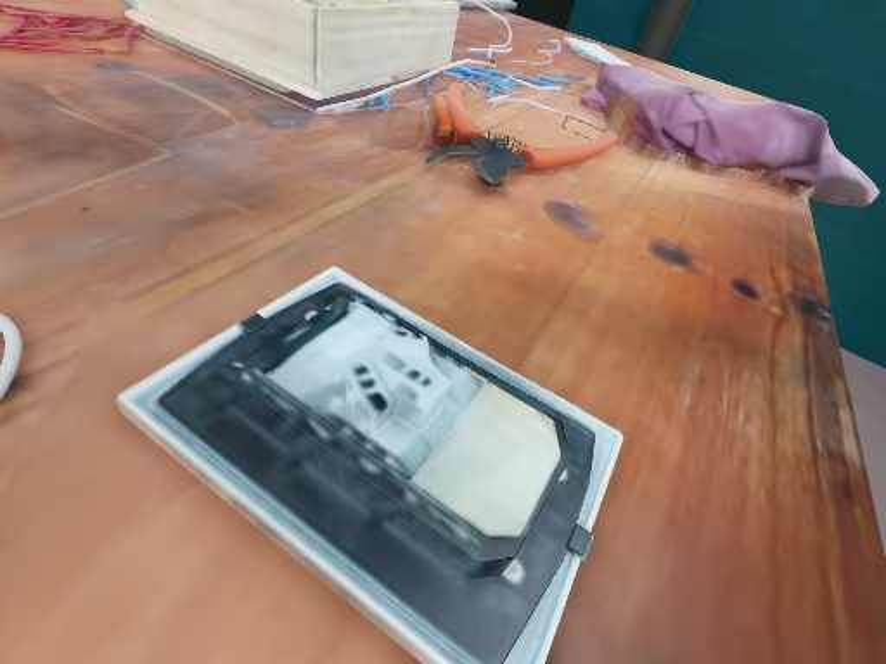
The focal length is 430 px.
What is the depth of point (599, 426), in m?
0.139
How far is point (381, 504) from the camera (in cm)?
10.1
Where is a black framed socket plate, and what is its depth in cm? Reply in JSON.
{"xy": [376, 476], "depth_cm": 9.9}
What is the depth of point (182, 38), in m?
0.308
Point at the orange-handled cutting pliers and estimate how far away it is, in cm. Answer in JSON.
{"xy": [490, 165], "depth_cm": 25.9}
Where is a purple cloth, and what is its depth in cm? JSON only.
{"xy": [776, 151], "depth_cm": 35.3}
